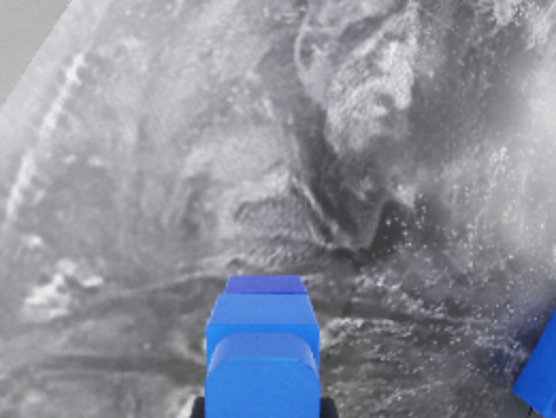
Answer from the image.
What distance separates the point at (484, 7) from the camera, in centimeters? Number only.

26.0

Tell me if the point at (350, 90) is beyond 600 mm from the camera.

No

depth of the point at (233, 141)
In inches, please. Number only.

10.2

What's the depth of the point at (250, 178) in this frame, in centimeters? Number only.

26.0

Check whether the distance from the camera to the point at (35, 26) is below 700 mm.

No

